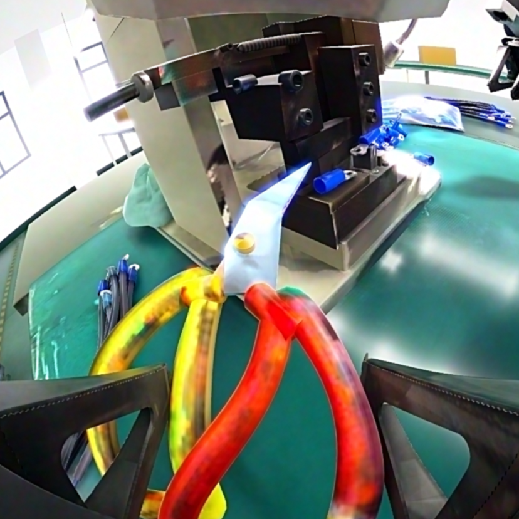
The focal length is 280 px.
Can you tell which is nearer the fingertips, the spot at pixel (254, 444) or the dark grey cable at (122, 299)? The spot at pixel (254, 444).
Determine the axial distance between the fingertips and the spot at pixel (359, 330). Around 0.105 meters.
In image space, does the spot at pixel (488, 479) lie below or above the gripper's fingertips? Below.
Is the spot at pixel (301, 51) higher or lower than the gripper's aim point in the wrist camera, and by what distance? 0.162 meters up.
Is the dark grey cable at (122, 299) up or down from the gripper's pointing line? Down.
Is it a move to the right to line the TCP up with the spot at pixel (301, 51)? Yes.
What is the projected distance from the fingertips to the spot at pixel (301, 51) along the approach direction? Around 0.080 meters.
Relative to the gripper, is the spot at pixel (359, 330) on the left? No.
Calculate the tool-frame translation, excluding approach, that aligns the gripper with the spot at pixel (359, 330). 0.067 meters right; 0.027 meters down.
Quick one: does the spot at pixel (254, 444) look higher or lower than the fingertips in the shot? Lower.
